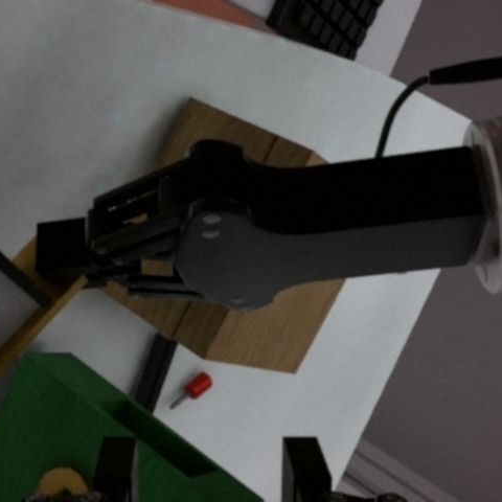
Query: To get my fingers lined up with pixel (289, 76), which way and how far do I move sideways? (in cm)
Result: Right: 5.0 cm
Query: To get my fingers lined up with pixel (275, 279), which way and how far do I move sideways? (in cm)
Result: Right: 2.5 cm
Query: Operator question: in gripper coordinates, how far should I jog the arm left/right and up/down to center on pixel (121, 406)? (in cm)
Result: Left: 3.3 cm, down: 4.6 cm
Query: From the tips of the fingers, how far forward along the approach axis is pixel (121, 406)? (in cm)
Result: About 15.1 cm
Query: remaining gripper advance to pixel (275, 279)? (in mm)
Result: About 99 mm
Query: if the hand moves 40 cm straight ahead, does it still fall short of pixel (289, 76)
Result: No
